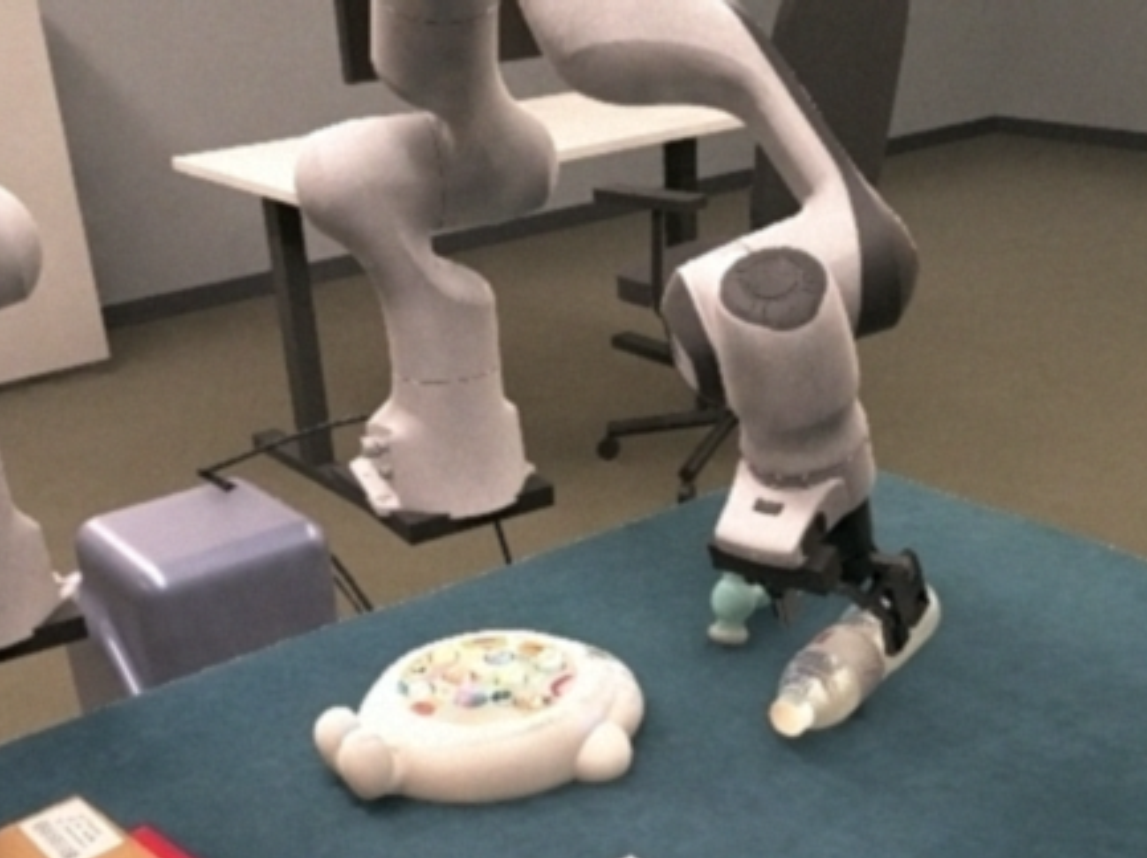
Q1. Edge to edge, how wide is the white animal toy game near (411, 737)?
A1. approx. 24.4 cm

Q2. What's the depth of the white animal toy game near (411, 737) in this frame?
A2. approx. 109.2 cm

